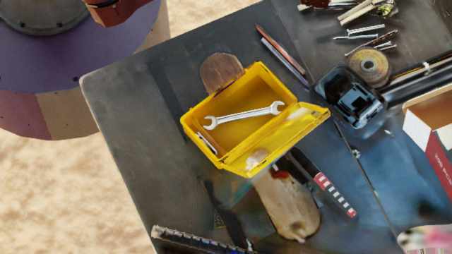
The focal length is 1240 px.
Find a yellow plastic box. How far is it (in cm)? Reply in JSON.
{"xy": [239, 156], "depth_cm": 202.7}
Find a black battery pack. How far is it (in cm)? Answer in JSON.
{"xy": [356, 107], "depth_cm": 206.0}
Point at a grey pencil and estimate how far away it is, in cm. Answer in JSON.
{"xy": [287, 63], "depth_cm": 213.7}
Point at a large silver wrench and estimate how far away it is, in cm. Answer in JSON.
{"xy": [232, 118], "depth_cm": 209.4}
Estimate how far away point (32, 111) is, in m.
2.892
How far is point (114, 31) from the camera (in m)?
2.870
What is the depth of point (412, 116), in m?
2.012
